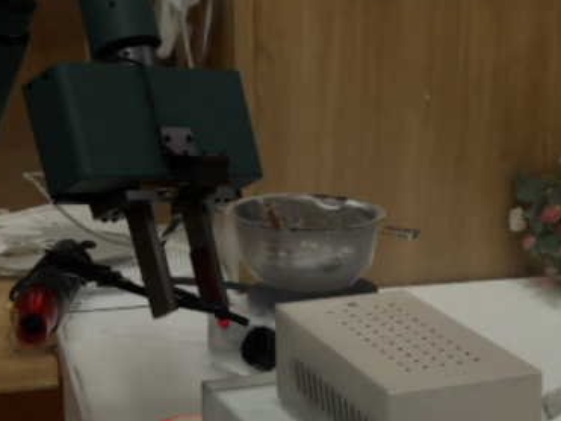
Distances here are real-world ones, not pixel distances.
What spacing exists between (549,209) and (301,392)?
57.5 centimetres

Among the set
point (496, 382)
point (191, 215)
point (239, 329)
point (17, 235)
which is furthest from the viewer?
point (17, 235)

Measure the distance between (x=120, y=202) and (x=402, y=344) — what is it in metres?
0.205

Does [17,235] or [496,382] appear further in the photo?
[17,235]

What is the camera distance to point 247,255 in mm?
1232

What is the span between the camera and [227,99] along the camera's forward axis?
1045 mm

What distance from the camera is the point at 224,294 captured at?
3.289 feet

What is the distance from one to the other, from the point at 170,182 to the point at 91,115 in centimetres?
6.8

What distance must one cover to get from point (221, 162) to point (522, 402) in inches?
9.99

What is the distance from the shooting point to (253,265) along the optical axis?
48.37 inches

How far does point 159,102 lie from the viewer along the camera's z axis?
1002mm

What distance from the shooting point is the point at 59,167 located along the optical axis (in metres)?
0.958

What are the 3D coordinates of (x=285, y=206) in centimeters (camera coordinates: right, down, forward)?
(0.4, -0.3, 130.5)

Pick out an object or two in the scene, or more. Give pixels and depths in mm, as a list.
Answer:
- silver pot [285, 261]: 1209 mm
- black glasses [85, 270]: 1010 mm

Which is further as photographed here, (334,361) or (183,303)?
(183,303)

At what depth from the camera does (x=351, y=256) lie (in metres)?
1.218

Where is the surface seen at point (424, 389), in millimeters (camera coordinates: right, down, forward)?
(71, 89, 801)

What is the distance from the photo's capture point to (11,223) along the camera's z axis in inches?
61.88
